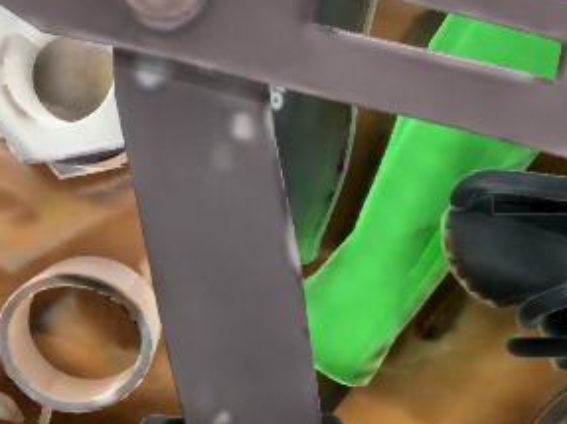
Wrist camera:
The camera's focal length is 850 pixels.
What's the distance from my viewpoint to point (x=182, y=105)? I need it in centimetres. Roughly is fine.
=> ~9cm.
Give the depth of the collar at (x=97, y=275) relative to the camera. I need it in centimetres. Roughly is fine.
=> ~16cm.
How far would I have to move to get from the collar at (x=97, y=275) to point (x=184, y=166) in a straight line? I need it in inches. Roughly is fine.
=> ~3in.
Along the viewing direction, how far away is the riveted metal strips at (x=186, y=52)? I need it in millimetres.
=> ~84mm.
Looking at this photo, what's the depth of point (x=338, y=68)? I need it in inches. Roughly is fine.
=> ~3in.
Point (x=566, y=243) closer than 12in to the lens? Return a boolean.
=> True
